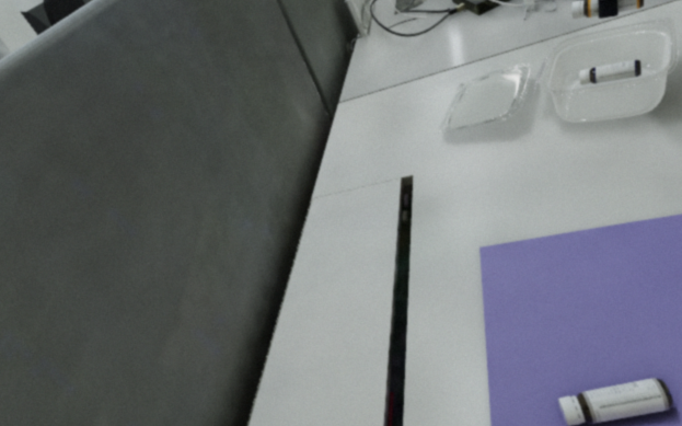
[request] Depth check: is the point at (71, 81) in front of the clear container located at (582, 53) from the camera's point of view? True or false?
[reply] True
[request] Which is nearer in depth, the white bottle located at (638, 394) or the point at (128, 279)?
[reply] The white bottle located at (638, 394)
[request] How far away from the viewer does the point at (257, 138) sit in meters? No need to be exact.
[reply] Approx. 0.76 m
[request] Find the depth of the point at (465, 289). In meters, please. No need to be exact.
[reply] Approx. 0.57 m
